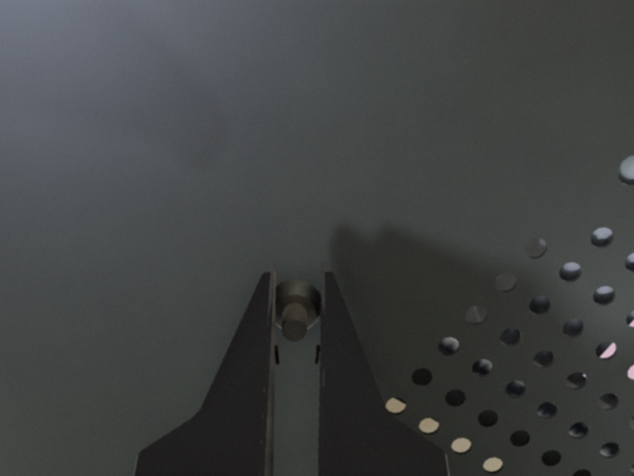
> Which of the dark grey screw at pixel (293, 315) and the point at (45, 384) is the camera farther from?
The point at (45, 384).
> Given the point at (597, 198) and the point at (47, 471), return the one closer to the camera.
The point at (597, 198).
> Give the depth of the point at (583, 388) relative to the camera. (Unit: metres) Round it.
About 0.14m.
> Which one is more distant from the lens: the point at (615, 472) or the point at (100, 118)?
The point at (615, 472).
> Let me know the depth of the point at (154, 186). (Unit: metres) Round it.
About 0.12m.
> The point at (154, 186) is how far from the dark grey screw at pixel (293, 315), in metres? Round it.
About 0.04m.
